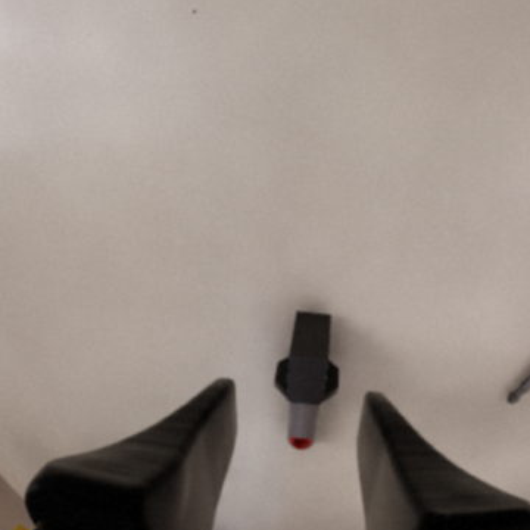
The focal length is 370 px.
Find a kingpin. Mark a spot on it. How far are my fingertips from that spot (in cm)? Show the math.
Where the fingertips would meet: pixel (297, 409), depth ≈ 11.5 cm
Kingpin: pixel (304, 361), depth ≈ 12.9 cm
Forward = object depth − fingertip depth = 12.9 − 11.5 = 1.4 cm
Right of the fingertips ≈ 0.2 cm
Down from the fingertips ≈ -1.4 cm
Distance = √(forward² + right² + down²) = √(1.4² + 0.2² + (-1.4)²) = 2.0 cm
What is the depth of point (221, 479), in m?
0.096
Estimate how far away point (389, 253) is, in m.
0.141
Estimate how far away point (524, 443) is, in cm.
18.7
